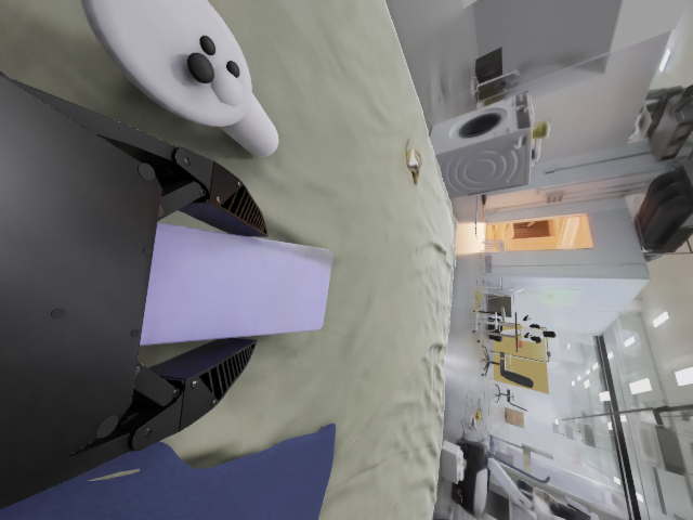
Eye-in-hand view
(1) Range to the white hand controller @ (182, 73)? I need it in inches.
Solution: It's roughly 4.8 inches from the lens.
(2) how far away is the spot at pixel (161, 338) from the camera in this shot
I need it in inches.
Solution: The depth is 4.8 inches.
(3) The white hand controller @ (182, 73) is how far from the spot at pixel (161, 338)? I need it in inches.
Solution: About 5.7 inches.
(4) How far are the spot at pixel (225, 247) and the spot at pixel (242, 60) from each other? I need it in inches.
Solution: Approximately 4.7 inches.
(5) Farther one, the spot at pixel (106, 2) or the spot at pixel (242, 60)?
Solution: The spot at pixel (242, 60) is further.
